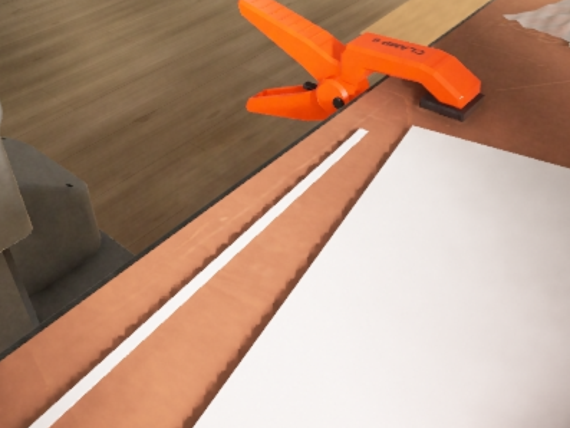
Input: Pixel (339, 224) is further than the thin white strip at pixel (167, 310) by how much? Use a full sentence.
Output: The distance from the camera to pixel (339, 224) exceeds that to the thin white strip at pixel (167, 310) by 0.036 m.
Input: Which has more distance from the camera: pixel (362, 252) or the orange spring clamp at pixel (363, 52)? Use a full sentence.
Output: In this photo, of the orange spring clamp at pixel (363, 52) and pixel (362, 252), the more distant one is the orange spring clamp at pixel (363, 52).
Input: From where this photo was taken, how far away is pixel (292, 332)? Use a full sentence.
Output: From the lens, pixel (292, 332) is about 0.188 m away.
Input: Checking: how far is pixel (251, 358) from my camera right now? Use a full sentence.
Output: From the viewpoint of this photo, pixel (251, 358) is 0.181 m away.
